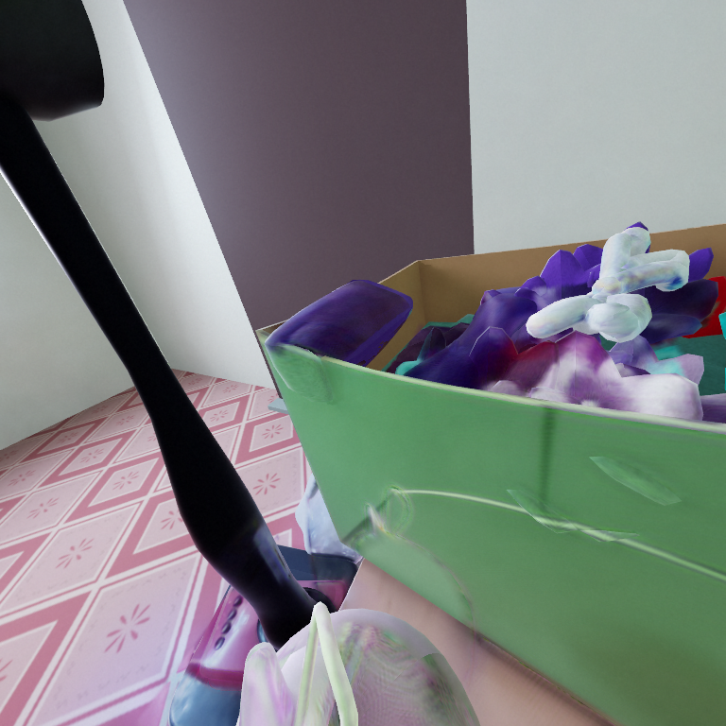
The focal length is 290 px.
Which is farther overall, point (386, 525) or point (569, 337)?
point (386, 525)

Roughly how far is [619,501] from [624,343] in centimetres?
6.7

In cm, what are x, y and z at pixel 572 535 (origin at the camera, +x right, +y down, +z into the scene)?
(4.9, 4.0, 6.7)

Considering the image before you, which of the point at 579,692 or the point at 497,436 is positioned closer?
the point at 497,436

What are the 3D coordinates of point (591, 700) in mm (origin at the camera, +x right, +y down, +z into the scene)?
(81, 121, 102)

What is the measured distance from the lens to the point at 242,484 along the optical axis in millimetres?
345

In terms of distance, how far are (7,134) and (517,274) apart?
34.8 cm

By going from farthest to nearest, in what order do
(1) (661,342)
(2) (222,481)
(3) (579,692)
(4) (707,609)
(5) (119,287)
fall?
(2) (222,481) → (5) (119,287) → (1) (661,342) → (3) (579,692) → (4) (707,609)

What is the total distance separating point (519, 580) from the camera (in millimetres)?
89

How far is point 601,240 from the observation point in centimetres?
16.7

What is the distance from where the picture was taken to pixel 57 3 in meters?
0.177

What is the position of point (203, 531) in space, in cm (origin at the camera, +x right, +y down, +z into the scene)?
(-16.6, 17.6, 29.8)

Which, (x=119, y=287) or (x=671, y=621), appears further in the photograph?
(x=119, y=287)

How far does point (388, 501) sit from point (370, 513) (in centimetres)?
2.4

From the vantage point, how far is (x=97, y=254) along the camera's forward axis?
227mm

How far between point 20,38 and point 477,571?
36.6 cm

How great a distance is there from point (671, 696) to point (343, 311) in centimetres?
14.2

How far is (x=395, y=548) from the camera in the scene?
0.135 metres

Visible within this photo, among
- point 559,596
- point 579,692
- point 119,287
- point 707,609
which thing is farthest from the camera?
point 119,287

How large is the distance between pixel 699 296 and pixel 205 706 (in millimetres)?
690

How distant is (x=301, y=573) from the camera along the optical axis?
0.541 metres

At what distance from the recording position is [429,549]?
11.4cm

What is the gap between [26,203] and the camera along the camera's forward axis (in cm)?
19.9
